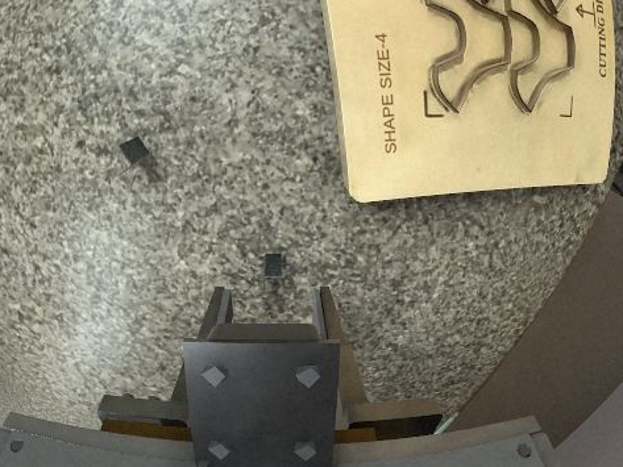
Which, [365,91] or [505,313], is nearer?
[365,91]

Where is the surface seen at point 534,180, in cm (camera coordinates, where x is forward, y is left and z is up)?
(17.0, -12.2, 3.1)

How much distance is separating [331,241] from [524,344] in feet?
6.227

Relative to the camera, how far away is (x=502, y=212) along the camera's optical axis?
0.654 feet

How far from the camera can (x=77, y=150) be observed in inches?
6.44

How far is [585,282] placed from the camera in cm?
147.0

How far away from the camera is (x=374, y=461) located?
0.225 ft

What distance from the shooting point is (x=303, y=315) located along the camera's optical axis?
0.221 m

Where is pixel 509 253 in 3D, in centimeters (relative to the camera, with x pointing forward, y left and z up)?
(21.3, -13.1, -1.1)

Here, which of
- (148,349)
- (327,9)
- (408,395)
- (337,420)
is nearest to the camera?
(337,420)

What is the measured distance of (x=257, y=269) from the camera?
0.204 metres

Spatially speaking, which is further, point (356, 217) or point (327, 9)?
point (356, 217)

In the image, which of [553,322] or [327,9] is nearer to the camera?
[327,9]

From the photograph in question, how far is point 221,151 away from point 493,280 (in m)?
0.190

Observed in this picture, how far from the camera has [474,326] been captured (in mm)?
238

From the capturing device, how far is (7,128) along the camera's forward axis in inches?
5.92

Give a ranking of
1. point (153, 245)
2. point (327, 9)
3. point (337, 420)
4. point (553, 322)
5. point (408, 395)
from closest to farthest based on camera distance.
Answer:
point (337, 420) < point (327, 9) < point (153, 245) < point (408, 395) < point (553, 322)

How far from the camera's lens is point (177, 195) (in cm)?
18.1

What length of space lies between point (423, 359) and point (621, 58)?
0.863ft

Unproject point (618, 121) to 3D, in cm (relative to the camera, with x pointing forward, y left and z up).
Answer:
(17.5, -21.2, 8.1)

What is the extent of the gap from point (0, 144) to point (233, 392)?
216 mm

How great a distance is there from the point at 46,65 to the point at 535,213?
0.302 metres

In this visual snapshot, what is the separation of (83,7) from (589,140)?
0.282m
